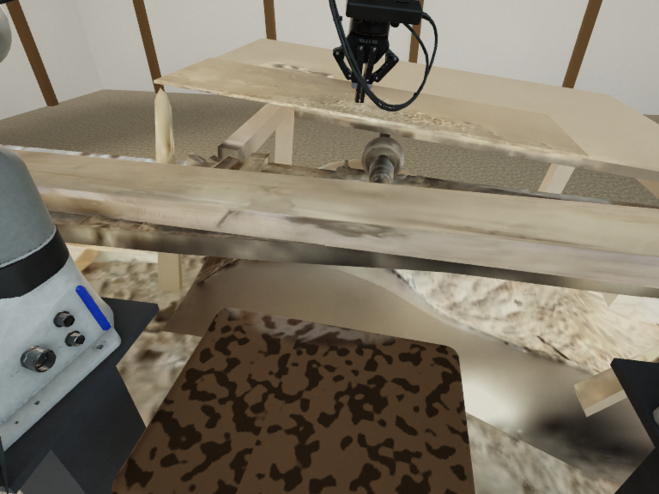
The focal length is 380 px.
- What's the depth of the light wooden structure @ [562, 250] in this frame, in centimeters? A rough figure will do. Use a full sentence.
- In camera coordinates, the light wooden structure @ [562, 250] has a depth of 54 cm.
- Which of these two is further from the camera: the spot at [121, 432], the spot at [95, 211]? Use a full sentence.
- Ranking the spot at [121, 432] and the spot at [95, 211] by depth, the farther comes out as the spot at [95, 211].
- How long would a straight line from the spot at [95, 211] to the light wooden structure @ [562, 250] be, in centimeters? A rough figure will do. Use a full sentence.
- distance from the spot at [95, 211] to the light wooden structure @ [562, 250] is roughly 80 cm
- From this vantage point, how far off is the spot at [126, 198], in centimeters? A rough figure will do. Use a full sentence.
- The spot at [126, 198] has a depth from the camera of 69 cm.
